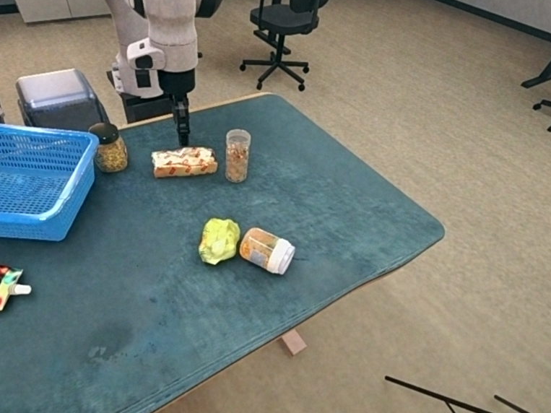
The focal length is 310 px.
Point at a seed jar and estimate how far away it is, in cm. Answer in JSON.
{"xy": [117, 149], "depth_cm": 73.9}
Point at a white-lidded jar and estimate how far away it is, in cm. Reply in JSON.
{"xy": [254, 242], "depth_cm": 59.4}
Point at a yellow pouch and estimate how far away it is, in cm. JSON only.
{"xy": [217, 233], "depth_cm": 61.7}
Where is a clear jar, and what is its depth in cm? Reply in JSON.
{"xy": [238, 169], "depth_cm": 75.2}
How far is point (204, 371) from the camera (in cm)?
50.0
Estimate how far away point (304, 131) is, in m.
0.958
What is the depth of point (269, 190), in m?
0.778
